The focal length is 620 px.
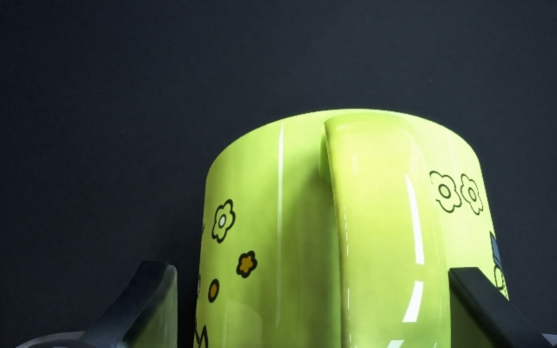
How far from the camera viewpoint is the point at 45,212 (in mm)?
238

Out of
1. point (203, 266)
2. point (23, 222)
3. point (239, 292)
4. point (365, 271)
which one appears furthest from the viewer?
point (23, 222)

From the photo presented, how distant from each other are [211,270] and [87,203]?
10.0cm

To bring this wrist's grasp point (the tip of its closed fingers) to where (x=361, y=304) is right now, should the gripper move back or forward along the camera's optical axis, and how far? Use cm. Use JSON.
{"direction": "back", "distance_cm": 3.0}

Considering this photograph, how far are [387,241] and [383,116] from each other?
3.3 cm

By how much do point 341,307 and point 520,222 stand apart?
0.158 metres

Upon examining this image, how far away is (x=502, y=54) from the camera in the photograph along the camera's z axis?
0.894ft

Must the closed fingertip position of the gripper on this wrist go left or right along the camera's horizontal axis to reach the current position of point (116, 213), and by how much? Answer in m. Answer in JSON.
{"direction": "left", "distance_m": 0.068}

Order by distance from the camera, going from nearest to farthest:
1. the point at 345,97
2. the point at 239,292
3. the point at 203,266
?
the point at 239,292, the point at 203,266, the point at 345,97

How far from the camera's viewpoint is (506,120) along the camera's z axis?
256mm

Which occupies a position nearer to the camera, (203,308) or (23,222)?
(203,308)

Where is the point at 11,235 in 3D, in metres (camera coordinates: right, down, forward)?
(-0.100, 0.023, 0.233)

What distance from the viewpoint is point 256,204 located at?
0.153m

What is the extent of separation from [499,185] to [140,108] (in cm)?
14.8

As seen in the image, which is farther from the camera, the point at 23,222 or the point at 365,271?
the point at 23,222

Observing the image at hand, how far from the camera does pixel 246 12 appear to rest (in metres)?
0.286

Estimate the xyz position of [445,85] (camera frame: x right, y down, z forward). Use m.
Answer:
(0.071, -0.037, 0.265)

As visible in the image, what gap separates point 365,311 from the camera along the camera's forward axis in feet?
0.311

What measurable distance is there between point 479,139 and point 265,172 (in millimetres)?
128

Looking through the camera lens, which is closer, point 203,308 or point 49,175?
point 203,308

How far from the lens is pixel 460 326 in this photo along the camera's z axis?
0.346ft

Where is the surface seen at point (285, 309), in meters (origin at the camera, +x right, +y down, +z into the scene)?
(0.001, 0.029, 0.135)

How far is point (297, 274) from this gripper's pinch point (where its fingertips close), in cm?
1.4

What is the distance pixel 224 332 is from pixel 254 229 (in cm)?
2.5

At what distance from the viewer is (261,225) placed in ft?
0.488

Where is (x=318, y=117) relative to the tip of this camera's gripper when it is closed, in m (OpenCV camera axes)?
(0.004, -0.042, 0.032)

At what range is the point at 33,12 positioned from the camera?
0.288m
